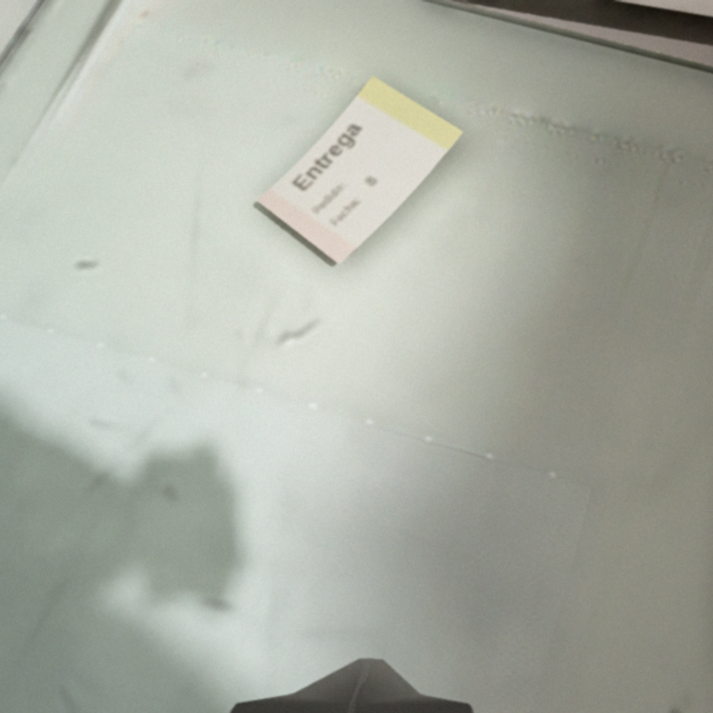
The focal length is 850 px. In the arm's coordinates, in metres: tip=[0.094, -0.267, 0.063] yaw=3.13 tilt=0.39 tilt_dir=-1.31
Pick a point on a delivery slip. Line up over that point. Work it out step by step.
Delivery slip: at (341, 197)
Where the gripper would land: (435, 684)
Error right in the image ≈ -0.029 m
Error up in the image ≈ 0.144 m
Image right, in the arm's axes = (cos(yaw), sin(yaw)) = (cos(3.13), sin(3.13)) = (-1.000, 0.012)
Image up, in the arm's axes = (-sin(yaw), cos(yaw)) = (-0.012, -1.000)
Move = error right * image right + error up * image up = -0.029 * (-1.000, 0.012) + 0.144 * (-0.012, -1.000) = (0.027, -0.144) m
Target = tip + move = (0.094, -0.267) + (0.027, -0.144) = (0.121, -0.411) m
Length of the move = sqrt(0.027^2 + (-0.144)^2) = 0.147 m
Lined up before moving (within 0.02 m)? 0.147 >= 0.02, so no
